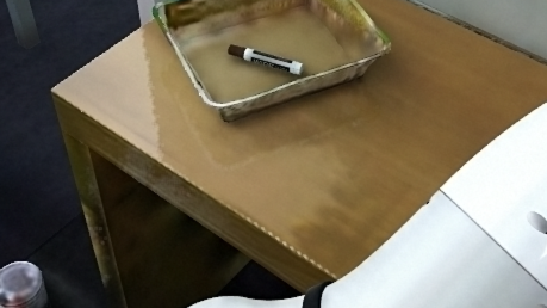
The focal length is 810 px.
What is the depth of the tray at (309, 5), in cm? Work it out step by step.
True size ≈ 29.1 cm
Edges: (183, 66), (360, 6)
Apparent size = √((360 - 183)² + (66 - 6)²) = 187 px
Depth = focal length · true size / apparent size = 810 · 29.1 / 187 = 126.0 cm
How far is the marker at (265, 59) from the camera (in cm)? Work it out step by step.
True size ≈ 9.3 cm
Edges: (244, 53), (302, 69)
Apparent size = √((302 - 244)² + (69 - 53)²) = 60 px
Depth = focal length · true size / apparent size = 810 · 9.3 / 60 = 125.6 cm
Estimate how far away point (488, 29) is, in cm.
130.9
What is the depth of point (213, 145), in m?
1.142
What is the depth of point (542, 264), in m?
0.443
